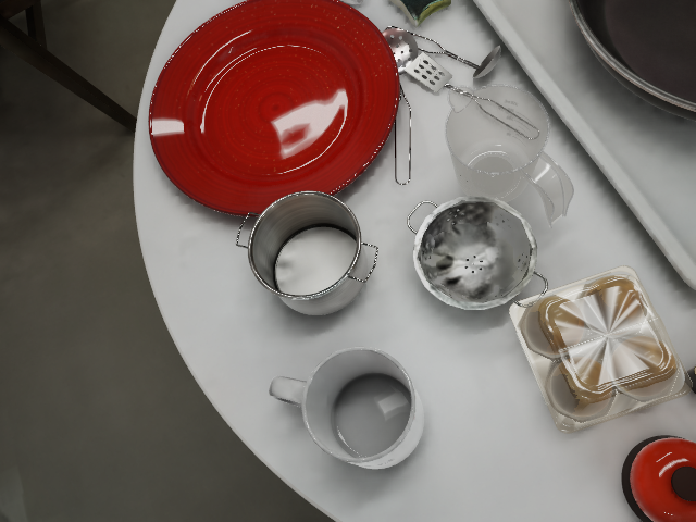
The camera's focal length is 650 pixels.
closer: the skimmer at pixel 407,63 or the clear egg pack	the clear egg pack
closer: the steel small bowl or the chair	the steel small bowl
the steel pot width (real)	95 mm
